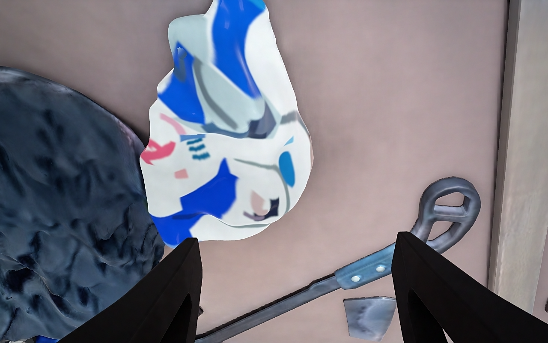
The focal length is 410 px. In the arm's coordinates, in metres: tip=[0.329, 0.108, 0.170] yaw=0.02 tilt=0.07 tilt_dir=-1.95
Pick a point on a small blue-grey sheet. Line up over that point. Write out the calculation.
Small blue-grey sheet: at (379, 315)
Going straight down, the gripper lands at: (295, 68)
Gap right in the image ~ 0.074 m
Gap up in the image ~ -0.213 m
Image right, in the arm's axes = (cos(yaw), sin(yaw)) = (cos(0.02), sin(0.02)) = (1.000, 0.020)
Image up, in the arm's axes = (-sin(yaw), cos(yaw)) = (-0.020, 1.000)
Move = gap right * image right + gap up * image up = 0.074 * (1.000, 0.020) + (-0.213) * (-0.020, 1.000) = (0.078, -0.212) m
New position = tip + move = (0.329, 0.108) + (0.078, -0.212) = (0.407, -0.104) m
Length of the move = sqrt(0.078**2 + (-0.212)**2) = 0.226 m
Lined up before moving (within 0.02 m)? 0.226 >= 0.02, so no
